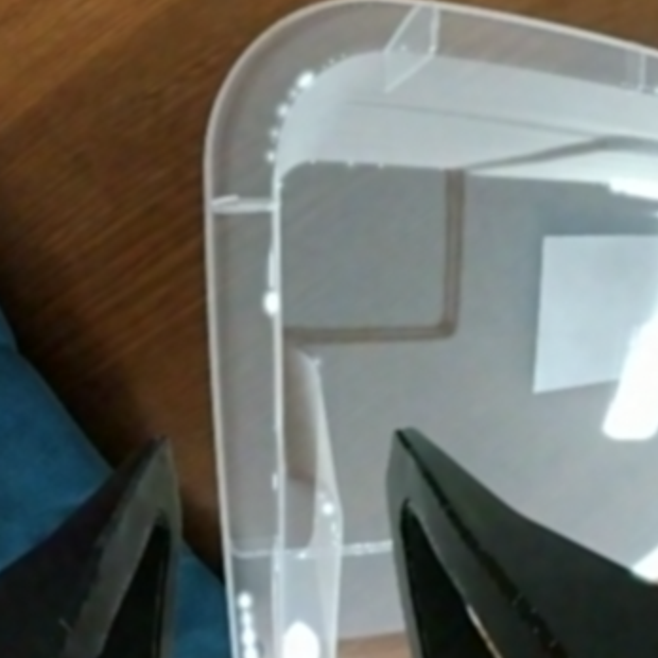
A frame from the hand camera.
[INFO] distance from camera to pixel x=86, y=653: 1.8 inches.
[INFO] dist pixel x=241, y=36 to pixel x=140, y=82: 1.7 inches.
[INFO] estimated depth of pixel x=48, y=301: 7.9 inches.
